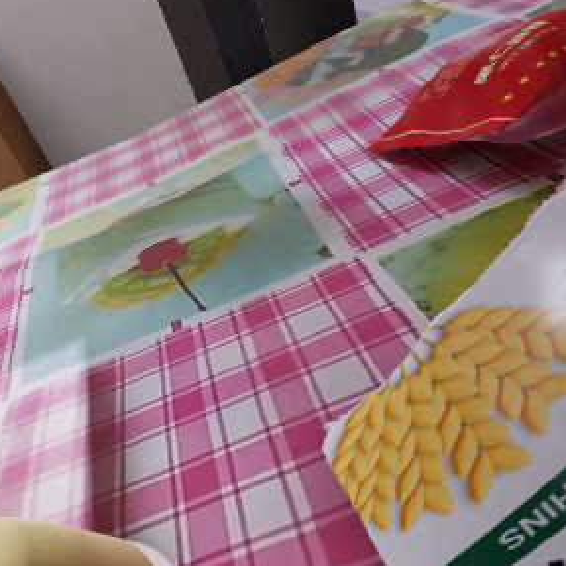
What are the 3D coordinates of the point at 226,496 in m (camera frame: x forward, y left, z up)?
(0.109, 0.013, -0.048)

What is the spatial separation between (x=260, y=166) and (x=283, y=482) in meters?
0.165

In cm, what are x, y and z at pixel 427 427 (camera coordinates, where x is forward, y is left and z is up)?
(7.7, -2.1, -2.2)

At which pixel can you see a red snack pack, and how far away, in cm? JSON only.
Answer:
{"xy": [515, 69], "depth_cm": 17.2}

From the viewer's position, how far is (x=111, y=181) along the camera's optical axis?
290 millimetres

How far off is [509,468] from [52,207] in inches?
10.94

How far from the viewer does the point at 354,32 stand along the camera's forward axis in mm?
337

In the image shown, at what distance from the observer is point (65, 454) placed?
134 millimetres

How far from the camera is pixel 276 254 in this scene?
0.188 meters

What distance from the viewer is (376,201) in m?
0.195

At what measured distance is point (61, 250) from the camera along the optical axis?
9.22 inches

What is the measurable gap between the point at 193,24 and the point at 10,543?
17.86 inches

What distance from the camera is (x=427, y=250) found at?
0.163m

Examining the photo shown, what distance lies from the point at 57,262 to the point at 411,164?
5.95 inches

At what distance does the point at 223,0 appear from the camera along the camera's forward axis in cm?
43.4
